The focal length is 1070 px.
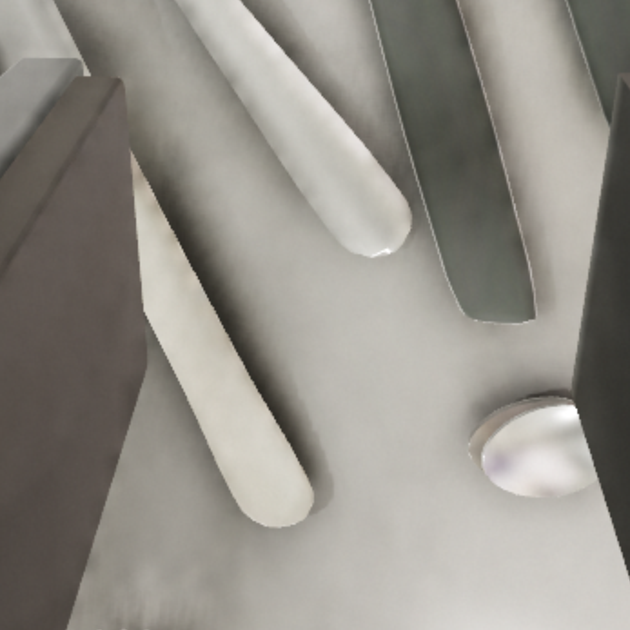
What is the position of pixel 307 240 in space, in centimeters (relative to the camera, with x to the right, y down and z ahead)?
(-0.2, -1.6, 23.1)

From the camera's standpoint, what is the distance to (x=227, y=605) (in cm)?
27.7

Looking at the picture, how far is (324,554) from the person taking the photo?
0.881ft

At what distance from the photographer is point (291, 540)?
0.267 metres

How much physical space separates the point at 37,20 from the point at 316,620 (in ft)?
0.541

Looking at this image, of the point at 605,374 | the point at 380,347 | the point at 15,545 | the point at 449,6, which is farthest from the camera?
the point at 380,347

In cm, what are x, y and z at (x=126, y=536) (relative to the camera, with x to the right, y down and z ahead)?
(-4.7, 5.6, 26.8)

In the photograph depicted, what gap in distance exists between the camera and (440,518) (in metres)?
0.262

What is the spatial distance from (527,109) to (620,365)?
0.520 feet

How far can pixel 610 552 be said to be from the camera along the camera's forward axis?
0.871 feet

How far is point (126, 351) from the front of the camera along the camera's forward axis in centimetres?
7.2

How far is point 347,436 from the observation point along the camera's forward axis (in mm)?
253

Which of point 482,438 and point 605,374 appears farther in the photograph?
point 482,438

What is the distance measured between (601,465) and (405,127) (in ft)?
0.488

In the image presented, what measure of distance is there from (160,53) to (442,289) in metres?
0.078

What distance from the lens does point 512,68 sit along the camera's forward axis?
21.3 centimetres

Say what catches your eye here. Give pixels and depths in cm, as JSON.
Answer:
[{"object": "beige handled knife", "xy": [244, 429], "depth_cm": 24.2}, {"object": "silver utensil", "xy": [256, 68], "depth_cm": 20.6}]

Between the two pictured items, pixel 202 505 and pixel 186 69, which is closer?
pixel 186 69
